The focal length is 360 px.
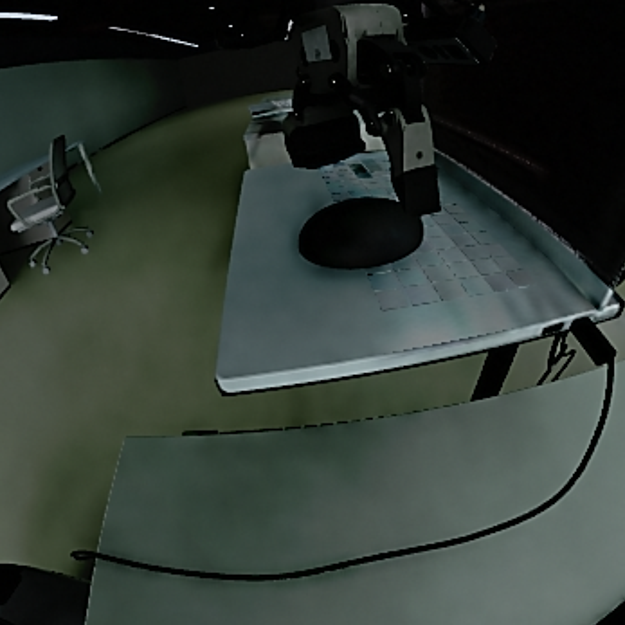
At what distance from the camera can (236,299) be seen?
22.2 centimetres

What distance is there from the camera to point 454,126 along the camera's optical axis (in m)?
0.324

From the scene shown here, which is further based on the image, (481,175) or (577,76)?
(481,175)

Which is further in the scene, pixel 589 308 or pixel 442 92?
pixel 442 92

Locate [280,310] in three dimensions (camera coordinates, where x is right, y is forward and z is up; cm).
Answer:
(-1.9, 20.9, 0.1)

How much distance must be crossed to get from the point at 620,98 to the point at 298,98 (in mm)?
205

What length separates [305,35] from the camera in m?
0.165

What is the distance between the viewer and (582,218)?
179mm

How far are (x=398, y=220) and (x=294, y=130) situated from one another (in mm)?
97

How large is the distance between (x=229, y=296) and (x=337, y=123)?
5.92 inches

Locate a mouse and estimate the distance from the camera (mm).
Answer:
(350, 222), 224 mm

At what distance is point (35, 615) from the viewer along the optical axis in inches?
13.46

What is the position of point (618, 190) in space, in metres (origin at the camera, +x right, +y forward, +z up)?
(0.179, 0.145, 0.070)

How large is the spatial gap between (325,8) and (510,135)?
188 millimetres

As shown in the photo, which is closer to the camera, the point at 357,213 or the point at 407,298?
the point at 407,298

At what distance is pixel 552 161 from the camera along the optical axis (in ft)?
0.650

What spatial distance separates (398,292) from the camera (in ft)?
0.684

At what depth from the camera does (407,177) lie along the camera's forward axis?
166 mm
